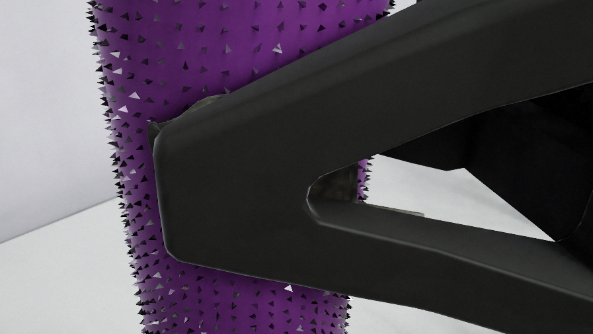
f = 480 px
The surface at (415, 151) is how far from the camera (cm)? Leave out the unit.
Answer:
11.6
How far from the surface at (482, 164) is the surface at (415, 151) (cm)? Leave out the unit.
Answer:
1.7
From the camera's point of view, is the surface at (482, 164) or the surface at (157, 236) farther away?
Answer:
surface at (482, 164)
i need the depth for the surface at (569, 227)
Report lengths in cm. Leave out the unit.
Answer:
9.4
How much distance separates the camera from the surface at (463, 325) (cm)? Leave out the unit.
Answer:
39.3
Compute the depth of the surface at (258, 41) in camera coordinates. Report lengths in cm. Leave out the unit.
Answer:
4.9
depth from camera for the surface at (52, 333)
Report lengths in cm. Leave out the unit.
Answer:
38.6
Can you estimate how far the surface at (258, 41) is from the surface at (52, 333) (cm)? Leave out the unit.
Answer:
41.3
